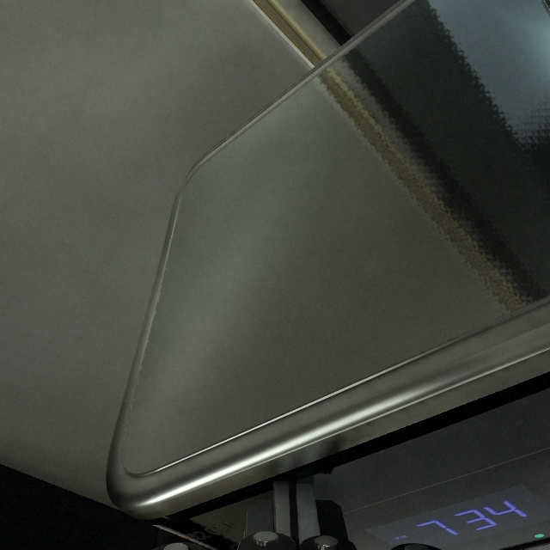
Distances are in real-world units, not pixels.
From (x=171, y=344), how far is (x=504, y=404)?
131mm

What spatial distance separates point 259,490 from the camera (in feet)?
0.59

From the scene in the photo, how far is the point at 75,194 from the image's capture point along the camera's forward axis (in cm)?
43.3

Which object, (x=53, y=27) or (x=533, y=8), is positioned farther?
(x=53, y=27)

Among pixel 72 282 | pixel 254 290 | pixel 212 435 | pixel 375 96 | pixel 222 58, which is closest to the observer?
pixel 212 435

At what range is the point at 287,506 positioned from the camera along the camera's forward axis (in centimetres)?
15.7

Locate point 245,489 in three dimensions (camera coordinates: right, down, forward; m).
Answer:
(-0.009, 0.063, 0.183)

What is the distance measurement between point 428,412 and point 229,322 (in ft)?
0.29

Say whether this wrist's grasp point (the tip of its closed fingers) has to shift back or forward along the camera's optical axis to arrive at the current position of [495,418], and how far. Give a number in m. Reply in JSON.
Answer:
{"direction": "back", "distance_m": 0.030}

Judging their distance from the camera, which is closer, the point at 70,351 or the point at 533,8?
the point at 533,8

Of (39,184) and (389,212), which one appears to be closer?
(389,212)

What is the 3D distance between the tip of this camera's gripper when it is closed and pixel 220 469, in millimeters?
24

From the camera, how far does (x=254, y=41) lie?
39.5cm

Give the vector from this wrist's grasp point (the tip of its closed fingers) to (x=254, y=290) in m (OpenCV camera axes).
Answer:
(-0.012, -0.062, 0.041)

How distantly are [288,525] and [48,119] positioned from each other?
333 mm

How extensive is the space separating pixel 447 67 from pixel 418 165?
0.04 metres

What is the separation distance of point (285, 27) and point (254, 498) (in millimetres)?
366

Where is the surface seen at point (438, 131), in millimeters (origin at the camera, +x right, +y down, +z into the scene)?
(51, -45, 195)

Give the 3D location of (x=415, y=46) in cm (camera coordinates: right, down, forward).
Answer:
(5.4, -8.7, 23.7)

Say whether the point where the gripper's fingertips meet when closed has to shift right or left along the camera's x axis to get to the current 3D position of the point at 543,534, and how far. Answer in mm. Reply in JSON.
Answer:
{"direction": "right", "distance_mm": 79}

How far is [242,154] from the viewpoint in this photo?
0.29 meters

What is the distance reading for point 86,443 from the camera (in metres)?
0.58

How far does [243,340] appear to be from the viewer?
8.03 inches

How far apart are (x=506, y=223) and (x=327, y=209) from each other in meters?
0.07

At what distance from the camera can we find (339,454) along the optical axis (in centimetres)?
16.6

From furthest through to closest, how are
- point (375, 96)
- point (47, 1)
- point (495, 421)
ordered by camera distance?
point (47, 1) > point (375, 96) > point (495, 421)

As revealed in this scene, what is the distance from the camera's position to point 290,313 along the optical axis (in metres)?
0.19
